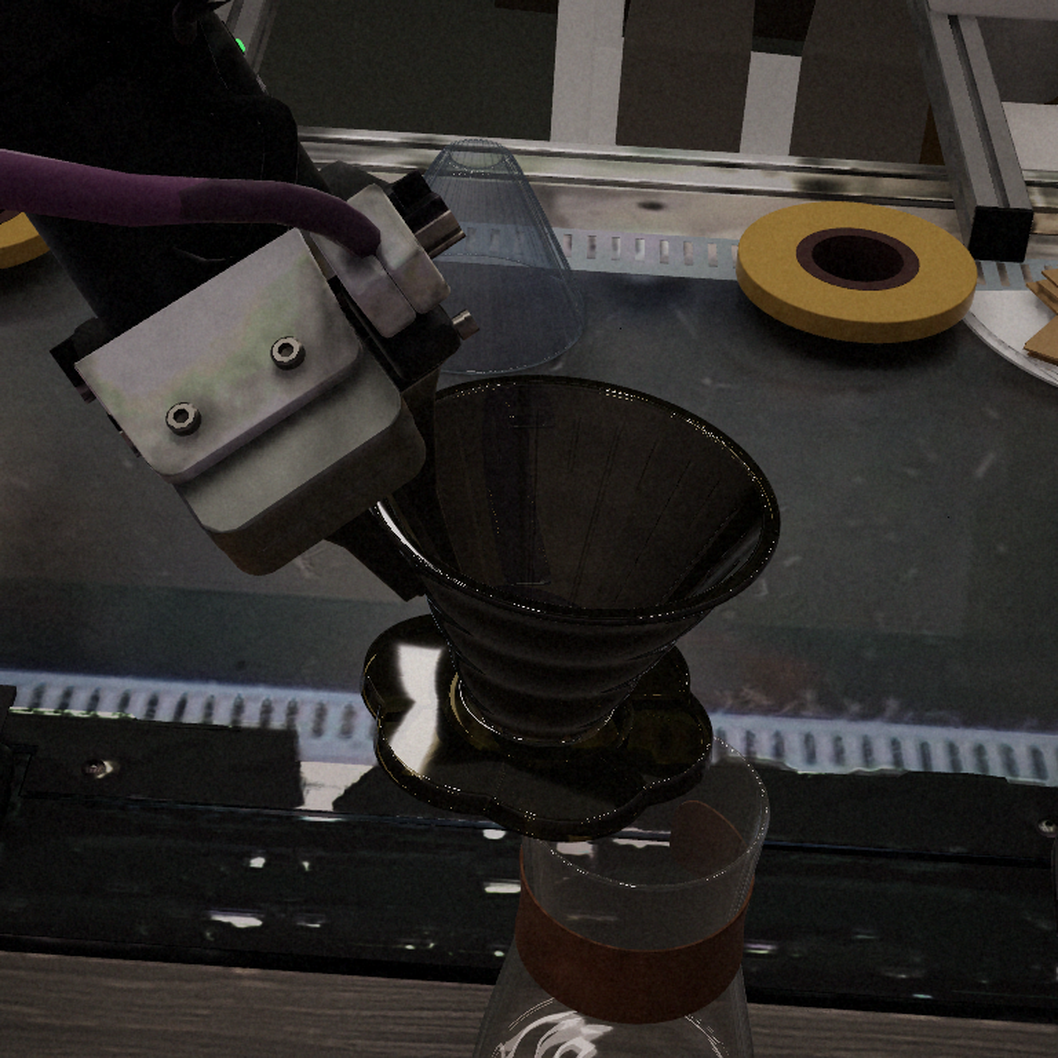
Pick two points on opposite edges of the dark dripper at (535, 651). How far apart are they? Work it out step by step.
True span ≈ 12.2 cm
Edges: (485, 816), (617, 385)
Apparent span = √((617 − 485)² + (816 − 385)²) = 451 px
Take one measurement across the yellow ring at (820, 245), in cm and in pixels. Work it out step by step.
True span ≈ 11.7 cm
Edges: (737, 252), (975, 292)
Apparent span = √((975 − 737)² + (292 − 252)²) = 241 px
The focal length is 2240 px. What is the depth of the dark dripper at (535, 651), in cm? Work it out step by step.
Depth = focal length × true span ÷ apparent span = 2240 × 12.2 ÷ 451 = 60.6 cm
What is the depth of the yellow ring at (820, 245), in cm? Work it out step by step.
Depth = focal length × true span ÷ apparent span = 2240 × 11.7 ÷ 241 = 108.7 cm
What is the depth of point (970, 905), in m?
0.796
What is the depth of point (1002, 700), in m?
0.884
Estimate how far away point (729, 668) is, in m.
0.891
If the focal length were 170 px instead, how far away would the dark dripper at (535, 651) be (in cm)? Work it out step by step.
Depth = focal length × true span ÷ apparent span = 170 × 12.2 ÷ 451 = 4.6 cm
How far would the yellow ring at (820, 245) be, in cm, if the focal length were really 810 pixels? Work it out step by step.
Depth = focal length × true span ÷ apparent span = 810 × 11.7 ÷ 241 = 39.3 cm
